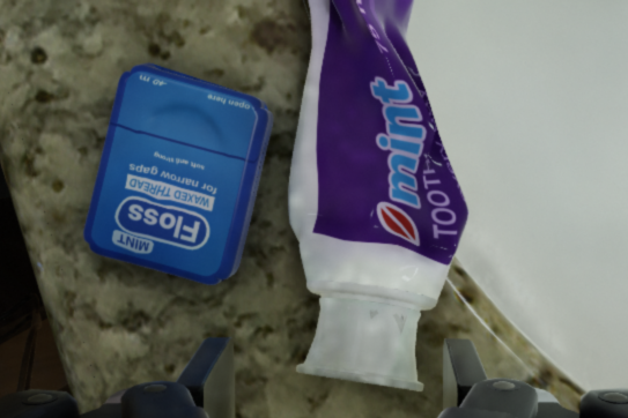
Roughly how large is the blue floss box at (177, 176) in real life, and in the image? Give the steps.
Real size ≈ 5.0 cm
Edge pixels: (156, 269), (201, 79)
Apparent size = √((201 − 156)² + (269 − 79)²) = 195 px
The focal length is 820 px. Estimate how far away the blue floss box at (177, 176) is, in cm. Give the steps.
Depth = focal length × real size ÷ apparent size = 820 × 5.0 ÷ 195 = 21.0 cm
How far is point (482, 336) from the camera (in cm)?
22.8
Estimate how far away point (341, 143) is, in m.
0.21
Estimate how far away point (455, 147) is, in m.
0.30
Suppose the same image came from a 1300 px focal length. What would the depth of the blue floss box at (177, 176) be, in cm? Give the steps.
Depth = focal length × real size ÷ apparent size = 1300 × 5.0 ÷ 195 = 33.3 cm
